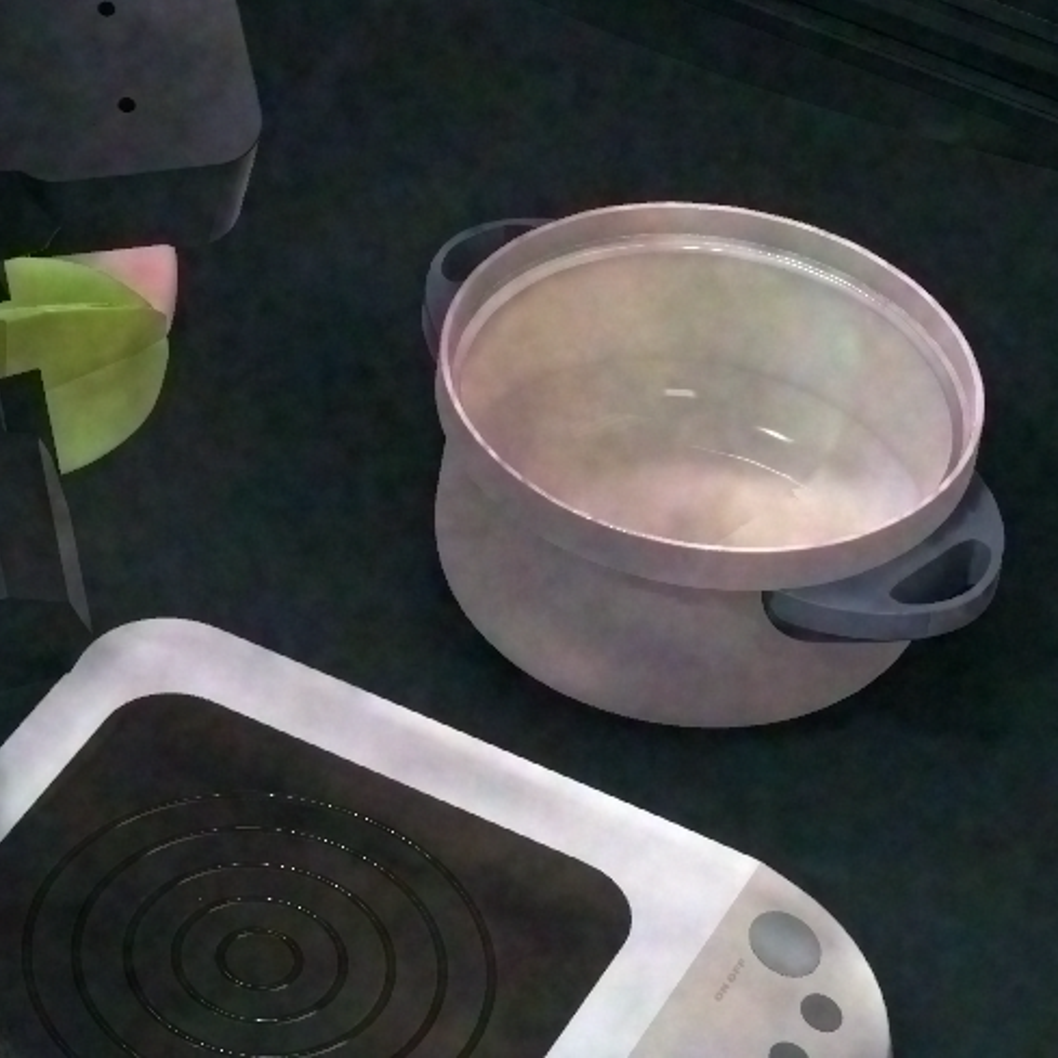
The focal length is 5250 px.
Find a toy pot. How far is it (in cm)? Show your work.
Pixel: (745, 461)
Endpoints: (439, 480), (977, 447)
Span in pixels = sqrt((977 - 439)^2 + (480 - 447)^2) = 539 px
True span: about 11.3 cm
Distance from the camera = focal length * true span / span in pixels = 5250 * 11.3 / 539 = 110.1 cm
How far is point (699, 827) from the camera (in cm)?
107.6
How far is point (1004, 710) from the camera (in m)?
1.11
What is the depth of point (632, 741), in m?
1.09
